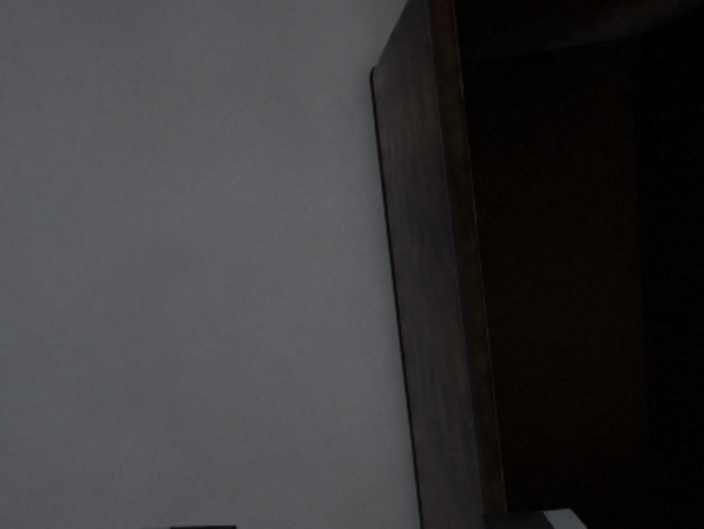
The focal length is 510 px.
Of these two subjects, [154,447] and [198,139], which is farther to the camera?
[154,447]

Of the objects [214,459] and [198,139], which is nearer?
[198,139]

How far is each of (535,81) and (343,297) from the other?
14.7 centimetres

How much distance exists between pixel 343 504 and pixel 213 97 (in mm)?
229

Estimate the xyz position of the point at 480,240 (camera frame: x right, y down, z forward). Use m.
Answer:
(0.067, -0.013, 0.263)

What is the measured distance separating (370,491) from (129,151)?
0.728ft

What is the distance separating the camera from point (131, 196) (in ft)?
0.861

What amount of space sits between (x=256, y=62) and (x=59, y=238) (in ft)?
0.438

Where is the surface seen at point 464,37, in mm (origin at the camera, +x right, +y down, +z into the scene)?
(43, -86, 191)

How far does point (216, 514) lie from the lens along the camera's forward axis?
292 mm

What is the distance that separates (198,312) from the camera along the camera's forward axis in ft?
0.894

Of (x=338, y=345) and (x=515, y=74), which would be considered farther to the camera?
(x=338, y=345)

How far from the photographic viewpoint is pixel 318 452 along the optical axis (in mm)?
286

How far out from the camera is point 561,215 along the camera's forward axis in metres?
0.261

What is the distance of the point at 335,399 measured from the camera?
0.922 ft

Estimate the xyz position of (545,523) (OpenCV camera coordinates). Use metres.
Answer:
(0.029, 0.039, 0.077)

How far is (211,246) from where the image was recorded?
0.875ft

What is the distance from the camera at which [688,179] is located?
22.0 centimetres

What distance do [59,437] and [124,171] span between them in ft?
0.482

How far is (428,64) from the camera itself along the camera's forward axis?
0.122m

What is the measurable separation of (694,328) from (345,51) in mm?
212
